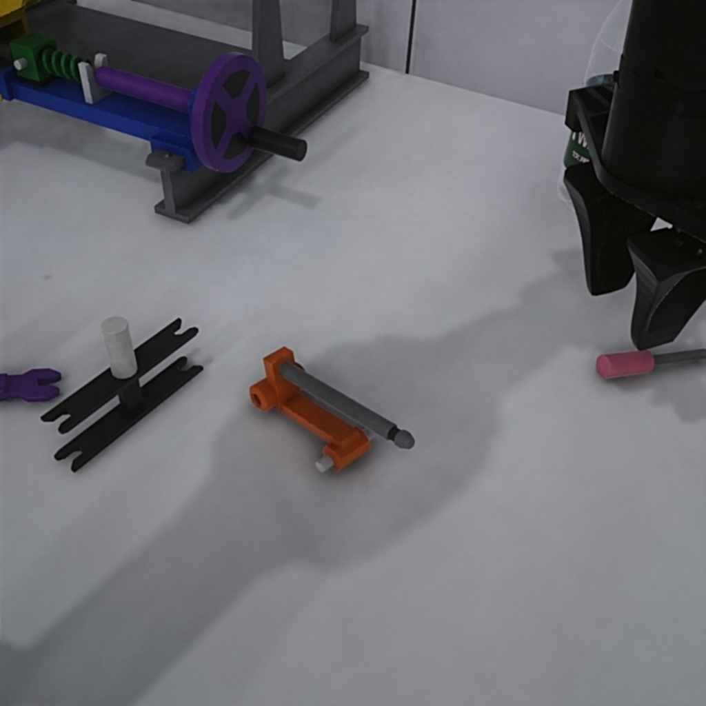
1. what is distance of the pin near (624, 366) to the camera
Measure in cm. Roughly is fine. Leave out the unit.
42
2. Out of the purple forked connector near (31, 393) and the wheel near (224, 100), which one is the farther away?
wheel
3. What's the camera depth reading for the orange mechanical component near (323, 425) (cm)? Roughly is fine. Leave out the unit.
37
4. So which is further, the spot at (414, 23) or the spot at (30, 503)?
spot at (414, 23)
